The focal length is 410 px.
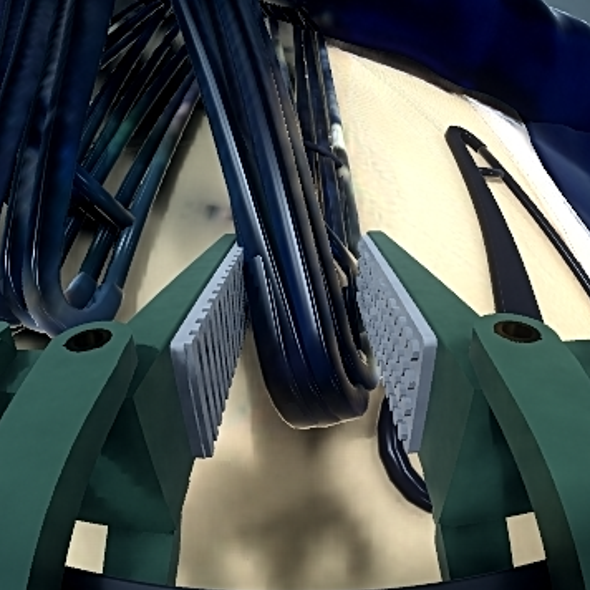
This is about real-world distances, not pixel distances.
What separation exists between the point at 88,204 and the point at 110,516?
0.356ft

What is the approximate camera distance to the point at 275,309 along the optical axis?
0.320ft

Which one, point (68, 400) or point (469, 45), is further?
point (469, 45)

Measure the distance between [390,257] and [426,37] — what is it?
316 mm

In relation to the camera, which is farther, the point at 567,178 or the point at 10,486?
the point at 567,178

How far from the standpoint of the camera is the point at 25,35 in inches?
4.43

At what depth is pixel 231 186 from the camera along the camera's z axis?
0.107 m

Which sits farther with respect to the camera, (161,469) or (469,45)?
(469,45)

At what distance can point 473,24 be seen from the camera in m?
0.286

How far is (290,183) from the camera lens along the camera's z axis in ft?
0.357

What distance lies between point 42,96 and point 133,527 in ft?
0.456

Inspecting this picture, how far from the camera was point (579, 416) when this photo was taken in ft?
0.089

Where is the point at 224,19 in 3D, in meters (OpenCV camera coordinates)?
(-0.026, -0.100, 0.123)

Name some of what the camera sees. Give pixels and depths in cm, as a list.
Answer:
- black plastic hanger [511,289]: 16.4 cm

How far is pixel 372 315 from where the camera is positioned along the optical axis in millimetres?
92

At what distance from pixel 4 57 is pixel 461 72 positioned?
354 millimetres

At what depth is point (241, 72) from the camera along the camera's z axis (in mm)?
119

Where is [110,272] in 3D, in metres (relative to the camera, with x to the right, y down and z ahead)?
(-0.057, -0.007, 0.117)
